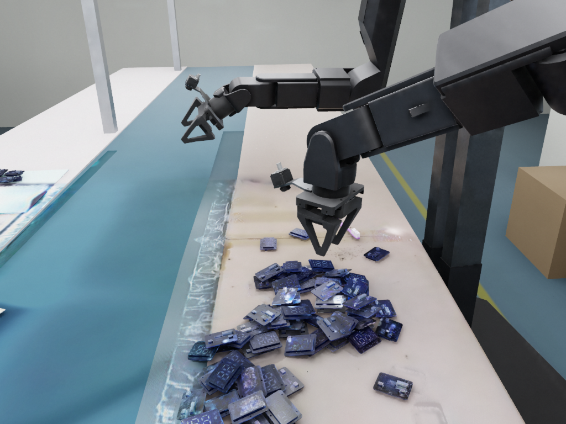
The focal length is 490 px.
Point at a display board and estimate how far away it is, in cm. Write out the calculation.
Pixel: (240, 414)
Edge pixels: (230, 415), (265, 400)
Size in pixels = sqrt((265 - 230)^2 + (415 - 400)^2) = 38 px
Physical size: about 4.3 cm
Distance from the camera = focal length * physical size / size in pixels = 490 * 4.3 / 38 = 55.4 cm
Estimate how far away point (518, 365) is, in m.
1.324
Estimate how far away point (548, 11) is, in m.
0.458
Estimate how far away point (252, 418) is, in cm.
56.1
